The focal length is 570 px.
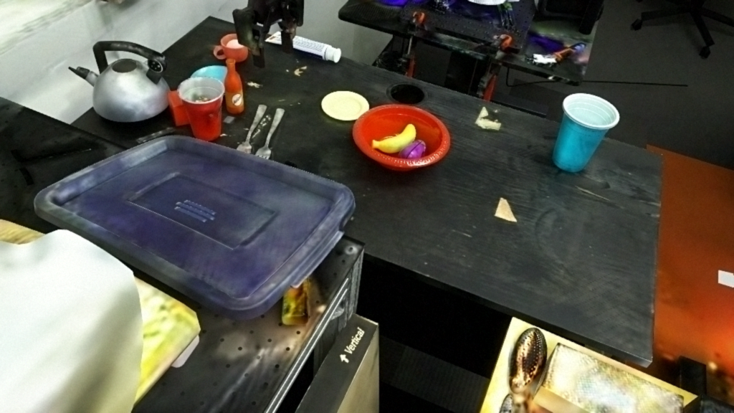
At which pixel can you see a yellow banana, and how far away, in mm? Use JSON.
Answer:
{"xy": [387, 145], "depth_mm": 1044}

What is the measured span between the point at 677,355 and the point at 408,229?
121.0 cm

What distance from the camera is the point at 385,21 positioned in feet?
4.545

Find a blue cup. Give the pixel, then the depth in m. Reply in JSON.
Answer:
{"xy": [589, 117], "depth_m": 1.064}

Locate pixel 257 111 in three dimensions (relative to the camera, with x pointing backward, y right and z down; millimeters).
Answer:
(-1120, -214, -186)

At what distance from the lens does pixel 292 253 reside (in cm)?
71.0

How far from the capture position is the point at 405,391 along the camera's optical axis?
5.076ft

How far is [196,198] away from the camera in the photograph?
0.784m

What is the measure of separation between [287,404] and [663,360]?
1.101 meters

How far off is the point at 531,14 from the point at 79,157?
110.6 centimetres

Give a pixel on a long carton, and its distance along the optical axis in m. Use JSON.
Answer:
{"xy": [336, 376], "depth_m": 0.831}

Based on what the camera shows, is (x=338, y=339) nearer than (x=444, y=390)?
Yes

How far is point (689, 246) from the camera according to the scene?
201.1cm

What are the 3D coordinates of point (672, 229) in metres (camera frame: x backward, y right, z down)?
(-2.060, 1.102, 0.084)

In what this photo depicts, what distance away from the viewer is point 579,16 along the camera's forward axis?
4.752 ft

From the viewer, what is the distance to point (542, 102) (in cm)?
253.9

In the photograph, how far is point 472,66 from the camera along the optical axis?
1465 millimetres

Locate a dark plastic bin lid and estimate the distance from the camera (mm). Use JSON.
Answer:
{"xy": [147, 201], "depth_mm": 772}

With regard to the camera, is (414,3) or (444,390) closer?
(414,3)

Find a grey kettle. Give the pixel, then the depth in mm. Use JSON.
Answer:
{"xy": [137, 97], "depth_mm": 1019}

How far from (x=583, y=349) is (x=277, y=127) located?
2.158ft

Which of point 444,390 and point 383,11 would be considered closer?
point 383,11
